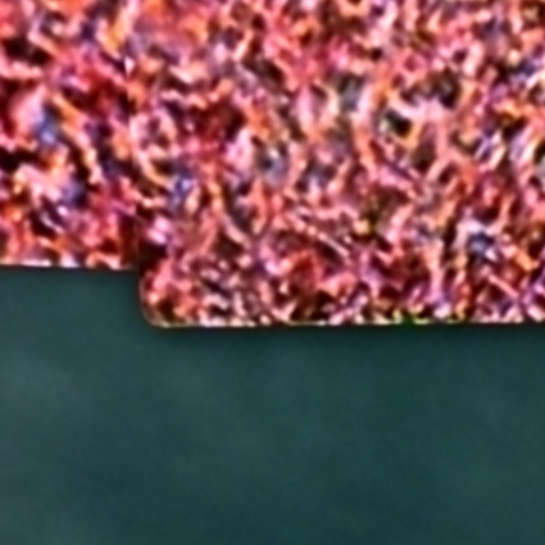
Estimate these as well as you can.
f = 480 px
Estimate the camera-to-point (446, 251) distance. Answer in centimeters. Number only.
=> 8.7
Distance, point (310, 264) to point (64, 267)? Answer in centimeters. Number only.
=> 4.4
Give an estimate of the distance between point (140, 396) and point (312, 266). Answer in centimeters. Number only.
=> 3.9
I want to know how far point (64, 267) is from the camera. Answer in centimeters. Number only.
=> 8.9
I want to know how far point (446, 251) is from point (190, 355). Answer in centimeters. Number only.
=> 4.9
